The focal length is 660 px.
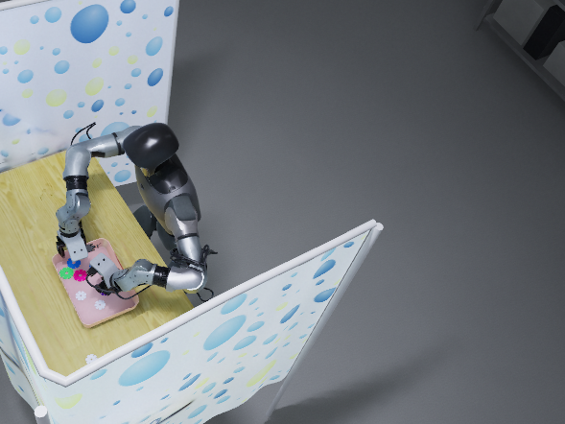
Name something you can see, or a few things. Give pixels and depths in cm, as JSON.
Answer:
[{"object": "pink storage tray", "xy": [89, 313], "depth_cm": 194.3}]

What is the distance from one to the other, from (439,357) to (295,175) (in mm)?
1141

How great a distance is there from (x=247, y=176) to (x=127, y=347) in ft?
6.98

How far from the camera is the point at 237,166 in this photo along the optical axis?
3.34m

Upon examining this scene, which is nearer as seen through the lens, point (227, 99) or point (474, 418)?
point (474, 418)

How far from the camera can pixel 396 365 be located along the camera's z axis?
2886mm

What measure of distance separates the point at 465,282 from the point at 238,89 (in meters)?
1.59

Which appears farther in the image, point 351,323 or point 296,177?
point 296,177

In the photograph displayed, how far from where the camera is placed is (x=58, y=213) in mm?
1827

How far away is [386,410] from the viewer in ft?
9.05

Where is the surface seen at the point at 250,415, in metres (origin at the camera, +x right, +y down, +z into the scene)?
(-0.127, 0.815, 2.623)

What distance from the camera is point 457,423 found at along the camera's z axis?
279.0cm

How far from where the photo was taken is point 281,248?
122.51 inches

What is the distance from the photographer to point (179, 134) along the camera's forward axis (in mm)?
3384

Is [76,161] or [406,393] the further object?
[406,393]

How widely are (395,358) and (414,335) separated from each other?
15.9cm

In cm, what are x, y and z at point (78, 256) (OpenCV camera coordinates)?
(-58.2, 12.7, 186.6)

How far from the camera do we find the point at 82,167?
183.0 cm
